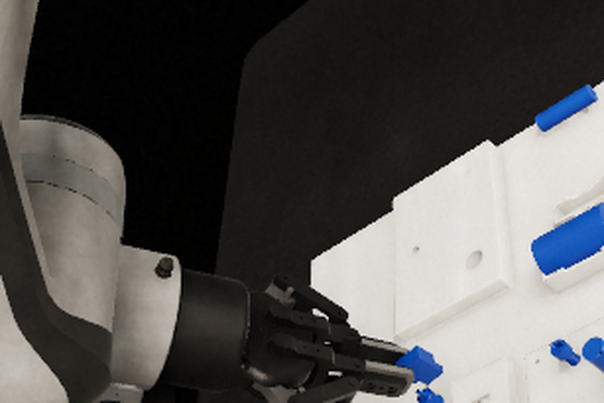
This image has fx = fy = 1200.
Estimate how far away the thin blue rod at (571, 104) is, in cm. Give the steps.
Actual size ~ 5.2 cm
Edges: (537, 126), (593, 91)
Size in the image = sqrt((593 - 537)**2 + (126 - 91)**2) = 66 px
Distance from the camera = focal length * actual size / size in the image = 1200 * 5.2 / 66 = 94.5 cm
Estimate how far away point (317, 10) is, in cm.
139.9
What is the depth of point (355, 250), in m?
1.064
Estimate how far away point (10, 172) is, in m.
0.513
